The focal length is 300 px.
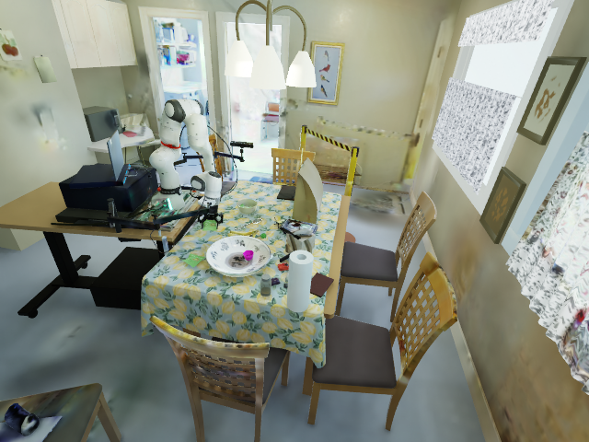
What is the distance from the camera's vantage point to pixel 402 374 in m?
1.391

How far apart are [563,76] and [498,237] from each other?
2.830 ft

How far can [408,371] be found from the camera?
4.468ft

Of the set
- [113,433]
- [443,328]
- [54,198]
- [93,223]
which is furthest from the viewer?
[54,198]

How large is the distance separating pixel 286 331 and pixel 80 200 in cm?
145.3

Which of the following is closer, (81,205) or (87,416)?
(87,416)

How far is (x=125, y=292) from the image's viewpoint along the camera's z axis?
2043 millimetres

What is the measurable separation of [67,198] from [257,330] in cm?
139.5

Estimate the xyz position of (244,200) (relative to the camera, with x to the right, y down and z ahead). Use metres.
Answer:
(-0.364, -0.150, 2.178)

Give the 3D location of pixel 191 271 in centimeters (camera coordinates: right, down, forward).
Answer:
(-53.4, 26.1, 156.1)

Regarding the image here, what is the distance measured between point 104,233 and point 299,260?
121.0 centimetres

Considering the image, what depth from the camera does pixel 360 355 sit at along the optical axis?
60.26 inches

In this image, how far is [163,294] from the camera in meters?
1.488

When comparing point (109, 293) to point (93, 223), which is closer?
point (93, 223)

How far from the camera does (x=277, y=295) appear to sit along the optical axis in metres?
1.444

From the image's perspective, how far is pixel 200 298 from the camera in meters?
1.451

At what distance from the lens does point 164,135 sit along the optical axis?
168.3cm
